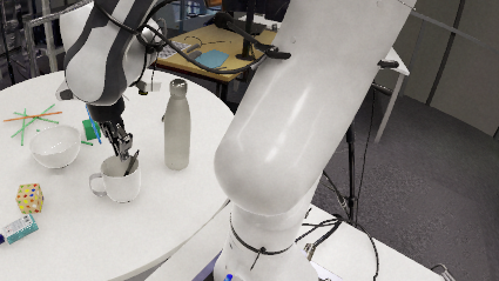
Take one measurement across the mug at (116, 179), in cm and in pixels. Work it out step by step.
Actual span ≈ 12.1 cm
Endpoints: (89, 179), (140, 179)
Span in the image = 140 - 89 = 51 px
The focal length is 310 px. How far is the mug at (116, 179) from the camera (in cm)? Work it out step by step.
Distance = focal length * actual span / span in the image = 310 * 12.1 / 51 = 73.5 cm
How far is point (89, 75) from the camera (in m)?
0.365
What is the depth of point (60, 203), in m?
0.723
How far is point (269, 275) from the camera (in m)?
0.464
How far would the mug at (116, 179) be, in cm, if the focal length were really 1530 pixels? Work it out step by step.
Distance = focal length * actual span / span in the image = 1530 * 12.1 / 51 = 363.0 cm
